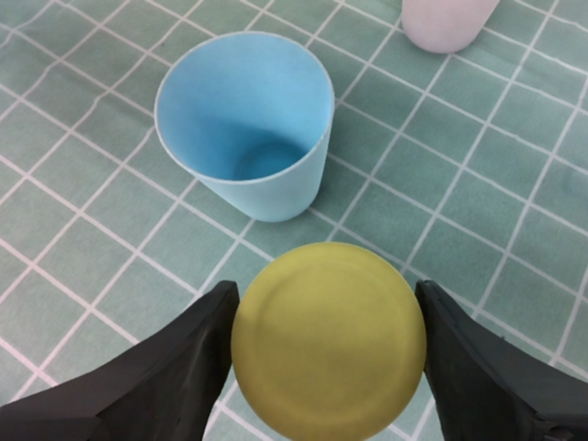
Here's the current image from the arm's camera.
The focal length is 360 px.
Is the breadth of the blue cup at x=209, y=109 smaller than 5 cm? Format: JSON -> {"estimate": false}
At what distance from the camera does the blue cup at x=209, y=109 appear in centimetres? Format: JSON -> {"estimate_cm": 18}
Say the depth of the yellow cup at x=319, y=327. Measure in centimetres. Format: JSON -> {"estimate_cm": 10}
